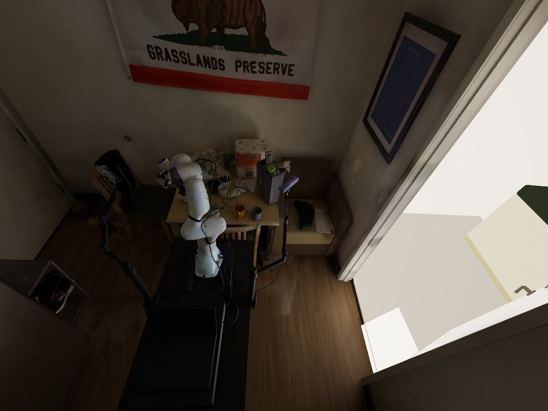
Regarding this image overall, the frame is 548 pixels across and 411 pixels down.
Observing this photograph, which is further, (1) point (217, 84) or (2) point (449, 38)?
(1) point (217, 84)

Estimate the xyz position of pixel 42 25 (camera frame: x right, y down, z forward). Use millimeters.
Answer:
(-1593, -1240, 1764)

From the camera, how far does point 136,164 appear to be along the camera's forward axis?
2.64 meters

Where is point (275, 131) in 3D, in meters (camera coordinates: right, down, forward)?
(0.031, -0.733, 2.389)

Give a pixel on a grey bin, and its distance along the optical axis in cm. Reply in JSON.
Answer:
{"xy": [269, 183], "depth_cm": 197.4}

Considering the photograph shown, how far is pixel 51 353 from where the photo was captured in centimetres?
153.8

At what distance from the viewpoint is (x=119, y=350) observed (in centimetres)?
196.9

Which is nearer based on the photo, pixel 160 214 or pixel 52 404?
pixel 52 404

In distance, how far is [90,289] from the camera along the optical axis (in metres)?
2.28

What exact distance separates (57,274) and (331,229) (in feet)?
7.60

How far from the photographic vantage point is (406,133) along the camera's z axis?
1.53 meters

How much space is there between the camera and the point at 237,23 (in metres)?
1.75

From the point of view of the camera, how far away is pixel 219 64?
194.1cm

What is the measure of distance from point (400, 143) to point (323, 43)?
99.4cm

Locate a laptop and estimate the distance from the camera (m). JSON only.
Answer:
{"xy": [185, 355], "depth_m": 1.231}

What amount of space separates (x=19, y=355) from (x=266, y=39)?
2.46m

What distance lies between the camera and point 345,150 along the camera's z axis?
2.55 meters

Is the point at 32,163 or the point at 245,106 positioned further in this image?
the point at 32,163

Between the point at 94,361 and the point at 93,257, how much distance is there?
3.250 ft
